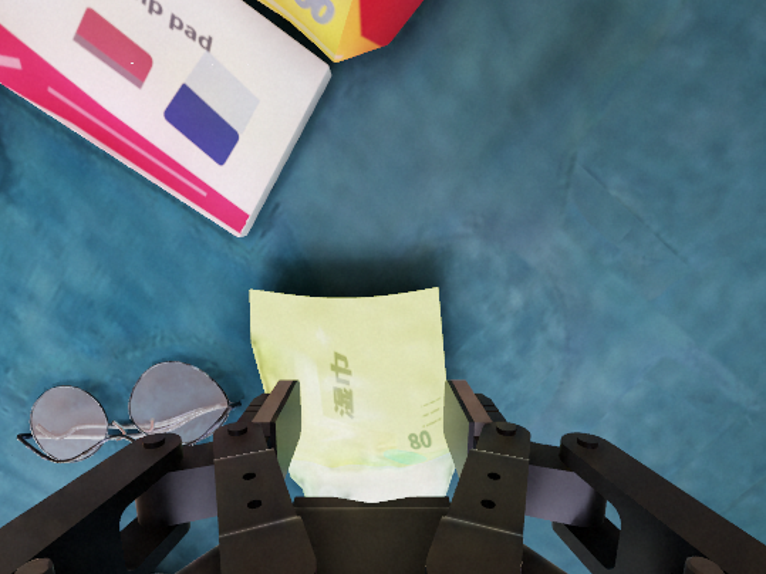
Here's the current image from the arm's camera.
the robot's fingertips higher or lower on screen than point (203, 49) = lower
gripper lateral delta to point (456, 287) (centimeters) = right by 4.7
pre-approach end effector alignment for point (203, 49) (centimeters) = left by 7.4, up by 13.9
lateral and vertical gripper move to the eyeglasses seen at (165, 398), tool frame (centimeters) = left by 12.2, down by 3.6
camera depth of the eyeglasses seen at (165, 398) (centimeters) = 25.3
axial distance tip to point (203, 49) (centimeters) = 6.9
